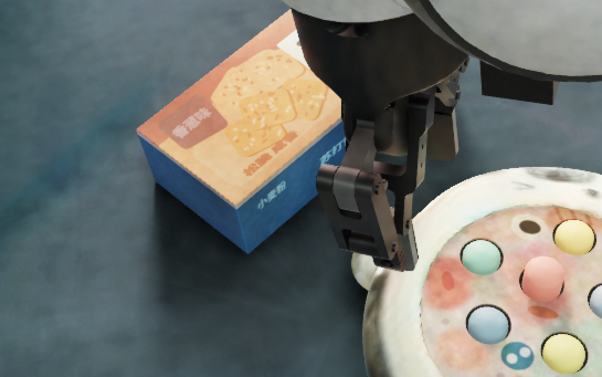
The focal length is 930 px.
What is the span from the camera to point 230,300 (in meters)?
0.573

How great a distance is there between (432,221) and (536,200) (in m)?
0.060

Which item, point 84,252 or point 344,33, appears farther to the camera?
point 84,252

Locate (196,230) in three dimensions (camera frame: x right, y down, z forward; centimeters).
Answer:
(-6.8, 2.7, 60.5)

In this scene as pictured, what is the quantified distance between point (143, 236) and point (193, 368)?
103 millimetres

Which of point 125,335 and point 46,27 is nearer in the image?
point 125,335

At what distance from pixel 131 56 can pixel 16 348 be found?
0.242 m

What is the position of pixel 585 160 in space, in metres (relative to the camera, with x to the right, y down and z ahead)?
(0.186, -0.018, 0.610)

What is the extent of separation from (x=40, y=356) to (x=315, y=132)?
216 millimetres

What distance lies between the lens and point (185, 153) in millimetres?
571

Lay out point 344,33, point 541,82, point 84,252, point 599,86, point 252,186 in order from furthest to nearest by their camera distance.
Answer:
1. point 599,86
2. point 84,252
3. point 252,186
4. point 344,33
5. point 541,82

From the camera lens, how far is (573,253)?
1.695 feet

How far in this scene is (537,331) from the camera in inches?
19.30

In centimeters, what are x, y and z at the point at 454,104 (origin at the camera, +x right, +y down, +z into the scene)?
(7.7, -4.2, 47.0)

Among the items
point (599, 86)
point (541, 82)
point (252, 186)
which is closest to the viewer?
point (541, 82)

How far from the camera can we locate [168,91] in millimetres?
677

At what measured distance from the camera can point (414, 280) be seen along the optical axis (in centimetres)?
51.3

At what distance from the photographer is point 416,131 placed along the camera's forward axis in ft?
1.314

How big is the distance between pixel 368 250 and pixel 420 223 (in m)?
0.135

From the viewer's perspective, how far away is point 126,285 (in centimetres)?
58.6

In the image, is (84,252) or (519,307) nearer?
(519,307)

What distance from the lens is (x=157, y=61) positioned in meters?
0.695

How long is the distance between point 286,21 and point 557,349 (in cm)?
28.3
